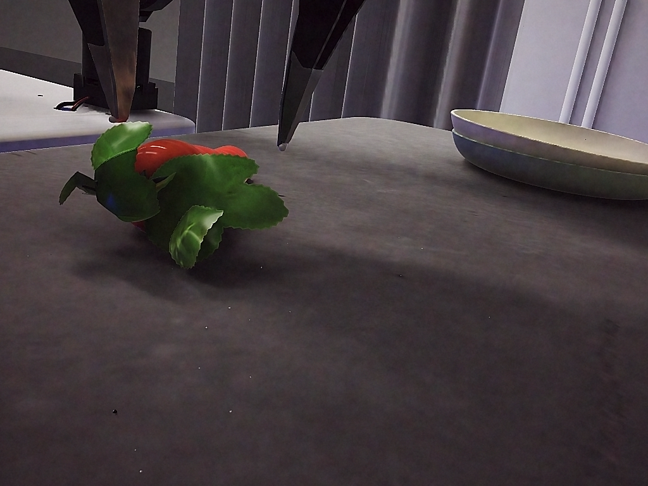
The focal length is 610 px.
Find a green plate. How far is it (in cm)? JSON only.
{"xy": [574, 176], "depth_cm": 45.2}
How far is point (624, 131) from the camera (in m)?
1.288
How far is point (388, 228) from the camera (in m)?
0.323
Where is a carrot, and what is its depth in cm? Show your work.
Location: (135, 179)
Edges: (93, 147), (253, 230)
Apparent size = sqrt((253 - 93)**2 + (230 - 147)**2) = 180 px
Real size ~ 6.4 cm
Distance = focal length * real size / apparent size = 610 * 6.4 / 180 = 21.7 cm
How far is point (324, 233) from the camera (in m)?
0.299
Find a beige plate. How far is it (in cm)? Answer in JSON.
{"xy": [607, 145], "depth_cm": 59.7}
